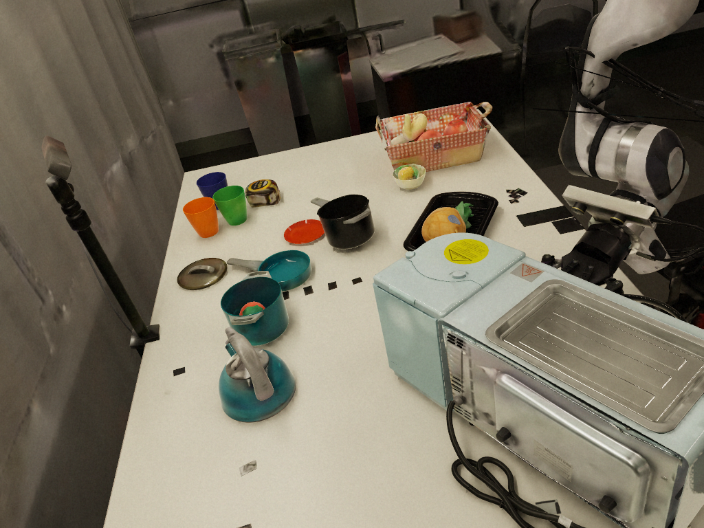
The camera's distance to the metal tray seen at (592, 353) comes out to 681 millimeters.
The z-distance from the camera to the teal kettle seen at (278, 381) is 938 millimeters.
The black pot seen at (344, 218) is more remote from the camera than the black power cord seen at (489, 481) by 462 millimeters.
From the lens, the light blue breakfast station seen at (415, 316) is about 803 millimeters away.
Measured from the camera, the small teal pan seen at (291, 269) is 1262 millimeters away.
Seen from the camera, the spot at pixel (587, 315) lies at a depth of 733 millimeters.
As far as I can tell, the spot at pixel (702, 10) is 1129 millimeters from the camera.
